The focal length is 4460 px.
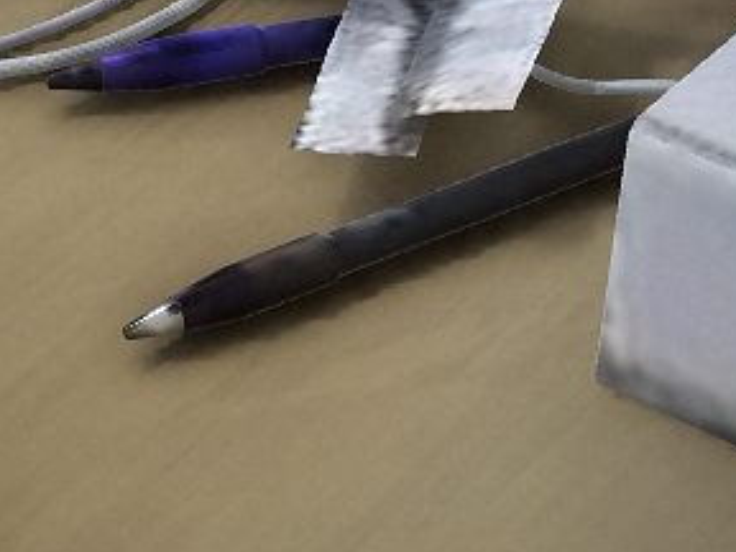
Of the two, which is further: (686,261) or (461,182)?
(461,182)

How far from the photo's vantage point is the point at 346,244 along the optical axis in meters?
0.882

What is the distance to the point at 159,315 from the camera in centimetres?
86.6

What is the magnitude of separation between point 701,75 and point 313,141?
3.61 inches

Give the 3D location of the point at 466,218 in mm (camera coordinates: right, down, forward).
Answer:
(20, -12, 894)

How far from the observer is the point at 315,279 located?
87.8cm

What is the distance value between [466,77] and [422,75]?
0.011 m

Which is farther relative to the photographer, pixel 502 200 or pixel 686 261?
pixel 502 200

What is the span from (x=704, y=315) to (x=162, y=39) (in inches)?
6.12

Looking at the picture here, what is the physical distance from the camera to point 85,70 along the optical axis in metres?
0.932

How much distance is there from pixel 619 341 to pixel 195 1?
6.15 inches

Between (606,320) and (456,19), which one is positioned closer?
(606,320)

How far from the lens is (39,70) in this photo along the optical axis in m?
0.944

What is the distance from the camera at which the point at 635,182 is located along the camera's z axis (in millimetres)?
837

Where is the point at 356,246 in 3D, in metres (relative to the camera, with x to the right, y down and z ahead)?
(-0.002, -0.006, 0.882)

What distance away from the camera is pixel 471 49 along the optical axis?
0.911m

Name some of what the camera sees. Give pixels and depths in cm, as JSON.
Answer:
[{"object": "white charging cable", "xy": [11, 70], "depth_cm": 94.2}, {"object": "crumpled silver strip", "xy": [384, 95], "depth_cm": 90.9}, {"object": "black pen", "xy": [376, 244], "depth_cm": 88.4}, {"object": "purple pen", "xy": [277, 44], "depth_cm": 93.9}]

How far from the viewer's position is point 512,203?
89.9cm
